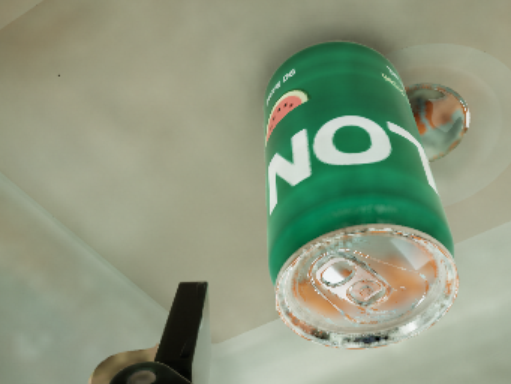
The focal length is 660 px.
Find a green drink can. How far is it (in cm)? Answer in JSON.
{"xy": [388, 243], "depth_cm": 18.3}
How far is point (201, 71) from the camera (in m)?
0.263
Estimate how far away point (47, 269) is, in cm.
32.3
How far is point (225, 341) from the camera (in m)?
0.377
